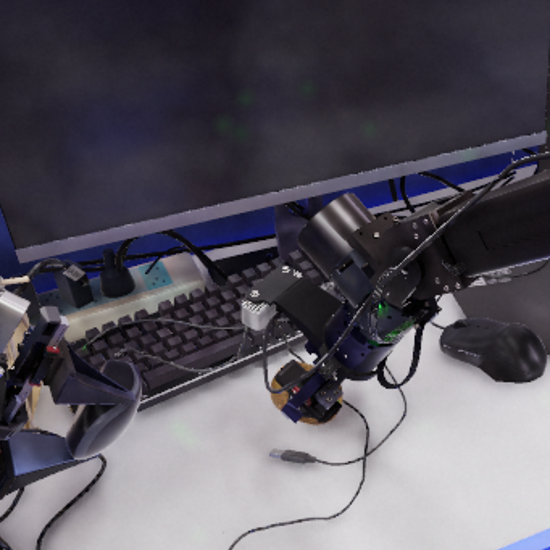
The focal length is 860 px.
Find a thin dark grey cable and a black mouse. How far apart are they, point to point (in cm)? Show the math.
Thin dark grey cable: at (304, 458), depth ≈ 79.2 cm
Black mouse: at (502, 360), depth ≈ 86.9 cm
Gap in the image plane ≈ 21.4 cm
Depth gap = 86.9 - 79.2 = 7.7 cm
Straight-line distance = sqrt(gap in the image plane^2 + depth gap^2) = sqrt(21.4^2 + 7.7^2) = 22.7 cm
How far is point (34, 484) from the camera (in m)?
0.80
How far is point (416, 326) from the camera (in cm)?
67.0
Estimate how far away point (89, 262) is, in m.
1.07
